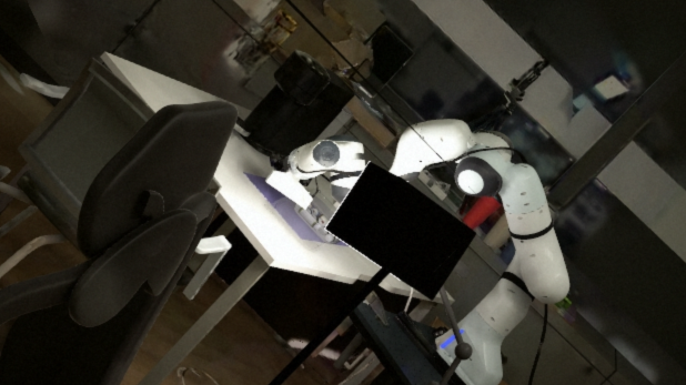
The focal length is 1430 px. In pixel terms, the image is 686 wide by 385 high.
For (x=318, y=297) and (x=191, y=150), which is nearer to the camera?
(x=191, y=150)

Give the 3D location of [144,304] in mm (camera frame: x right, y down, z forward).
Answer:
(-365, 207, 2639)

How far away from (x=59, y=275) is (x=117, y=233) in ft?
0.43

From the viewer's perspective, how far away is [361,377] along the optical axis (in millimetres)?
4659

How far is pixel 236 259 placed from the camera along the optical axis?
5.45 metres

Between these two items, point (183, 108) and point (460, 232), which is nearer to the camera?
point (183, 108)

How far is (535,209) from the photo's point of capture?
11.801ft

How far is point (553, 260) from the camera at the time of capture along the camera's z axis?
3.62 metres

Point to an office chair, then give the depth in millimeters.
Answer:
(80, 330), 2293 millimeters

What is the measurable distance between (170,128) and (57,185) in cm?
128.6

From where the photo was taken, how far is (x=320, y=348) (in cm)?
375.0

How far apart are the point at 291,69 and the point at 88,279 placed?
2082 mm

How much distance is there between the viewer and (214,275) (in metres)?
5.44

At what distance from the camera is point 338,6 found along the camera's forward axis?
5.65 metres

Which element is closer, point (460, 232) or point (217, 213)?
point (460, 232)

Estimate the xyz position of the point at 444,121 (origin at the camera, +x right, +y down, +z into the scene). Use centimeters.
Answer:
(25.8, -18.0, 363.0)

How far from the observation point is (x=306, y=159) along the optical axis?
12.244 feet

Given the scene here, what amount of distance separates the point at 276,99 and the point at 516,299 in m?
0.99
